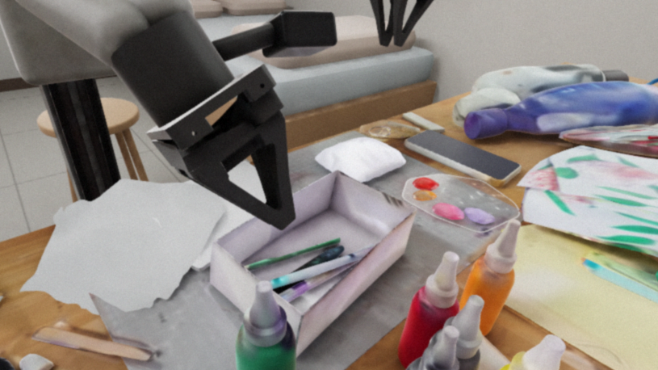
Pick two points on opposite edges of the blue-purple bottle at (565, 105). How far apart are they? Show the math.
Actual size ≈ 8.2 cm
Opposite edges: (564, 85), (568, 130)
Size in pixels = sqrt((568 - 564)^2 + (130 - 85)^2) = 45 px
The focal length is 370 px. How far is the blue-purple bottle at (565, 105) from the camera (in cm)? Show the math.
Distance = focal length * actual size / size in pixels = 370 * 8.2 / 45 = 67.4 cm
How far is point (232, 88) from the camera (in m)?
0.195
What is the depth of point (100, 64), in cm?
71.4
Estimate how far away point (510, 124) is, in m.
0.627
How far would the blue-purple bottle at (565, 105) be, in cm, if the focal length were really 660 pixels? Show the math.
Distance = focal length * actual size / size in pixels = 660 * 8.2 / 45 = 120.3 cm
